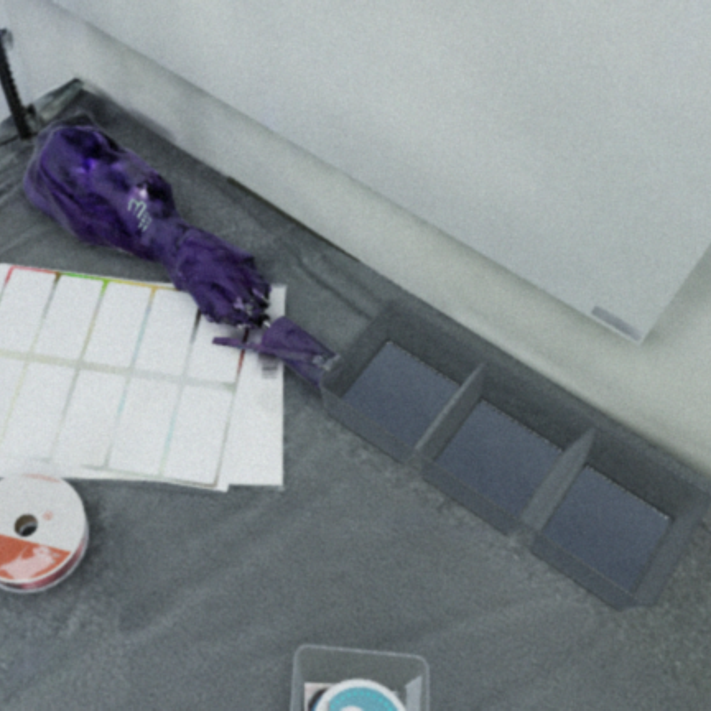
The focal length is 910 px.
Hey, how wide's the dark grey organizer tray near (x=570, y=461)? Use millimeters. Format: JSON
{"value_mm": 128}
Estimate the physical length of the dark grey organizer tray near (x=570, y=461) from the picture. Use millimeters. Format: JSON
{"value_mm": 337}
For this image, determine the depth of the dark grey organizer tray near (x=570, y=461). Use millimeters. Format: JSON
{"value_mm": 787}
